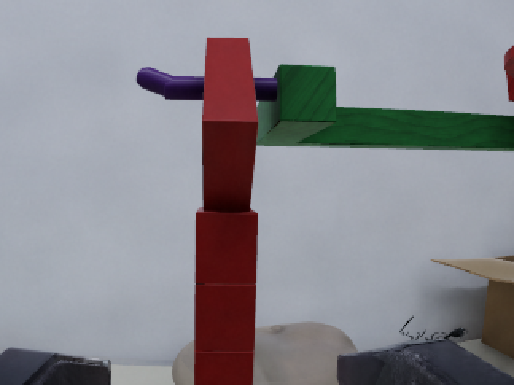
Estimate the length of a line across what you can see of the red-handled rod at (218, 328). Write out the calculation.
Real span ≈ 1.4 cm
Edges: (194, 328), (254, 329)
Span in pixels = √((254 − 194)² + (329 − 328)²) = 60 px
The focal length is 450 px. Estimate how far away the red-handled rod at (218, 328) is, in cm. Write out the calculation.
Depth = focal length × real span ÷ span in pixels = 450 × 1.4 ÷ 60 = 10.5 cm
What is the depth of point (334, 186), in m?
0.672
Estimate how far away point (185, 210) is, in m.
0.655
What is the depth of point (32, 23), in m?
0.657
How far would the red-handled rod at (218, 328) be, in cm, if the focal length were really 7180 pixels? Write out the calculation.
Depth = focal length × real span ÷ span in pixels = 7180 × 1.4 ÷ 60 = 167.5 cm
